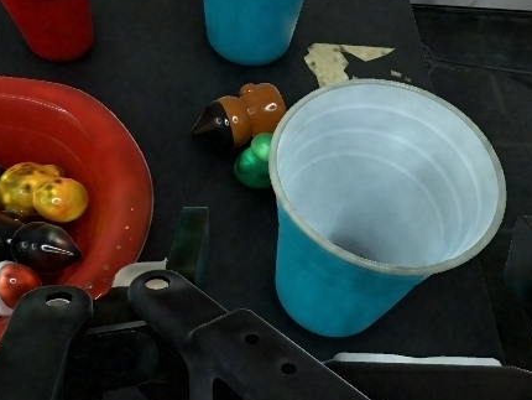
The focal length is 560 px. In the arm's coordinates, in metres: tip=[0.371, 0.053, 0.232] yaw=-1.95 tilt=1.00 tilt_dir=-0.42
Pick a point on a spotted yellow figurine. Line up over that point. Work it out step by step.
Spotted yellow figurine: pixel (63, 203)
Where the gripper would land: (283, 366)
Error right in the image ≈ -0.123 m
Error up in the image ≈ 0.067 m
Image right, in the arm's axes = (cos(yaw), sin(yaw)) = (cos(-1.95), sin(-1.95)) = (-0.370, -0.929)
Image up, in the arm's axes = (-sin(yaw), cos(yaw)) = (0.929, -0.370)
Move = error right × image right + error up × image up = -0.123 × (-0.370, -0.929) + 0.067 × (0.929, -0.370) = (0.108, 0.089) m
Goal = tip + move = (0.371, 0.053) + (0.108, 0.089) = (0.479, 0.142) m
Length of the move = √(0.108² + 0.089²) = 0.140 m
Lined up to begin with (within 0.02 m)? 0.140 ≥ 0.02, so no
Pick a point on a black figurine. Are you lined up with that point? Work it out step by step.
Black figurine: pixel (41, 247)
Where the gripper would land: (283, 366)
Error right in the image ≈ -0.126 m
Error up in the image ≈ 0.039 m
Image right, in the arm's axes = (cos(yaw), sin(yaw)) = (cos(-1.95), sin(-1.95)) = (-0.370, -0.929)
Image up, in the arm's axes = (-sin(yaw), cos(yaw)) = (0.929, -0.370)
Move = error right × image right + error up × image up = -0.126 × (-0.370, -0.929) + 0.039 × (0.929, -0.370) = (0.083, 0.103) m
Goal = tip + move = (0.371, 0.053) + (0.083, 0.103) = (0.454, 0.156) m
Length of the move = √(0.083² + 0.103²) = 0.132 m
Lined up (within 0.02 m)? 0.132 ≥ 0.02, so no
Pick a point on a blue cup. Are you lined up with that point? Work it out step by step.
Blue cup: pixel (428, 188)
Where the gripper would land: (283, 366)
Error right in the image ≈ 0.060 m
Error up in the image ≈ 0.067 m
Image right, in the arm's axes = (cos(yaw), sin(yaw)) = (cos(-1.95), sin(-1.95)) = (-0.370, -0.929)
Image up, in the arm's axes = (-sin(yaw), cos(yaw)) = (0.929, -0.370)
Move = error right × image right + error up × image up = 0.060 × (-0.370, -0.929) + 0.067 × (0.929, -0.370) = (0.040, -0.081) m
Goal = tip + move = (0.371, 0.053) + (0.040, -0.081) = (0.411, -0.028) m
Length of the move = √(0.040² + (-0.081)²) = 0.090 m
Lined up (within 0.02 m)? 0.090 ≥ 0.02, so no
